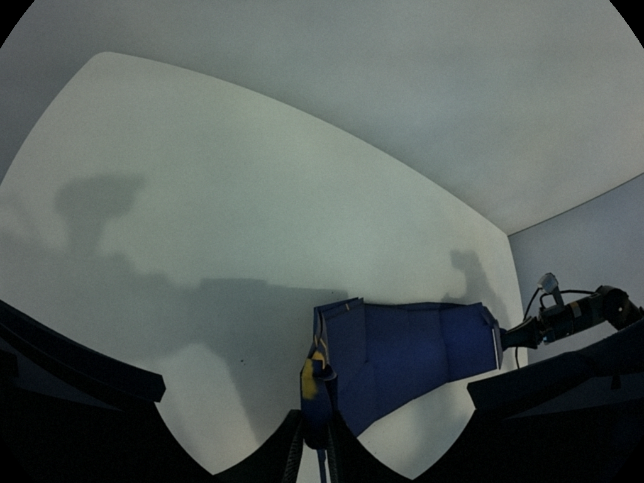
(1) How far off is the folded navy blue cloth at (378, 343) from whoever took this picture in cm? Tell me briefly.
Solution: Depth: 27.4 cm.
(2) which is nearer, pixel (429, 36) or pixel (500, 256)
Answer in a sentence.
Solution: Pixel (429, 36) is closest.
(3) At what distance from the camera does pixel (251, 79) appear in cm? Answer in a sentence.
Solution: The depth is 31.4 cm.
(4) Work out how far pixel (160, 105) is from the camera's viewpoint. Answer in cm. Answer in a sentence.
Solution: It's about 23.3 cm away.
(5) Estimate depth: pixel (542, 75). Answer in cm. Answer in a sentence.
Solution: Its depth is about 24.5 cm.
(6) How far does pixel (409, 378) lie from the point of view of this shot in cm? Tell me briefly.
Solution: 28.7 cm from the camera.
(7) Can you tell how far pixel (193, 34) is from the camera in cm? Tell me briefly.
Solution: Around 23.1 cm.
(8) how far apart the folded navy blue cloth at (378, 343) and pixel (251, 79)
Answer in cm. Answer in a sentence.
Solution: My estimate is 39.0 cm.
